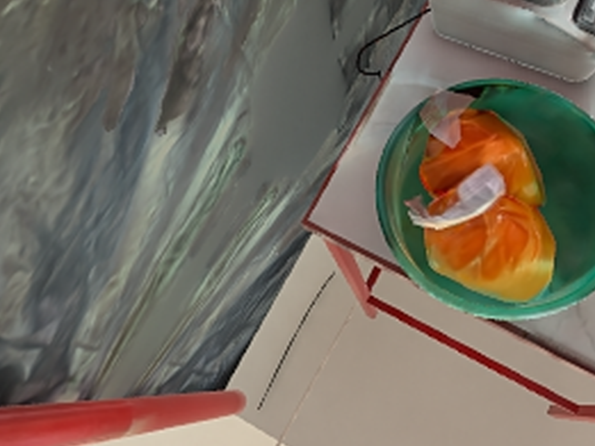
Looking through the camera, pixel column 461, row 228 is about 26.3 inches away.
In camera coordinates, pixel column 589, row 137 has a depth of 25.7 inches.
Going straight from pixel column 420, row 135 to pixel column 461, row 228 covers 4.9 inches.
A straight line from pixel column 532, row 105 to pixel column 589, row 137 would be 2.8 inches long.
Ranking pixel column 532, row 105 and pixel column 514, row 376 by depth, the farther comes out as pixel column 514, row 376.
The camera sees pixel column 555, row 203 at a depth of 28.5 inches.
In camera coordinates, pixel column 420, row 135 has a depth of 28.3 inches.
